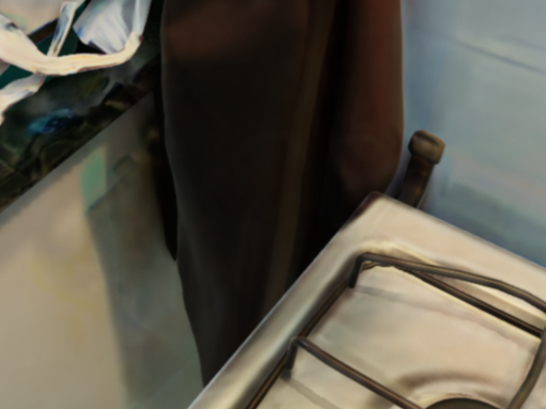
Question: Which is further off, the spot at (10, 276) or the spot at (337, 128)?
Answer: the spot at (10, 276)

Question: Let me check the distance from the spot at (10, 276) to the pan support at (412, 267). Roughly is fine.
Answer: 33 cm

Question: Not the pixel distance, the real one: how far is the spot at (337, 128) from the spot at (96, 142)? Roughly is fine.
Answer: 23 cm

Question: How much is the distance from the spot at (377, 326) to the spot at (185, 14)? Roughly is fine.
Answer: 22 cm

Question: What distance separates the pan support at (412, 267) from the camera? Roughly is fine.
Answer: 42 cm

